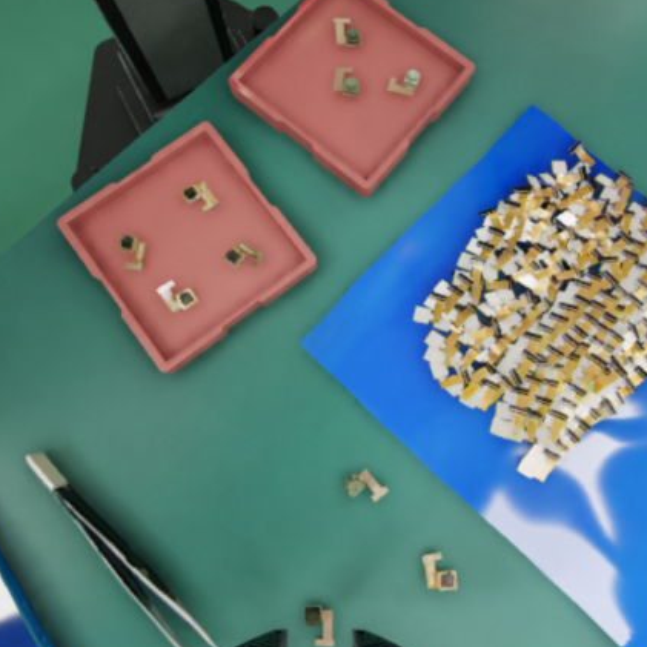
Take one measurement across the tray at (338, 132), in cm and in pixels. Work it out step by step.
Physical span ≈ 10.1 cm
Edges: (284, 26), (420, 132)
Span in pixels = √((420 − 284)² + (132 − 26)²) = 172 px
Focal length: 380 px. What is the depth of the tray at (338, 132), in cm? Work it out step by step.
Distance = focal length × physical span ÷ span in pixels = 380 × 10.1 ÷ 172 = 22.3 cm
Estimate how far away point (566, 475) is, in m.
0.20
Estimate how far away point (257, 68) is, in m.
0.22
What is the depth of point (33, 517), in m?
0.19
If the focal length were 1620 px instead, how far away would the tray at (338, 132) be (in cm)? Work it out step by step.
Distance = focal length × physical span ÷ span in pixels = 1620 × 10.1 ÷ 172 = 95.1 cm
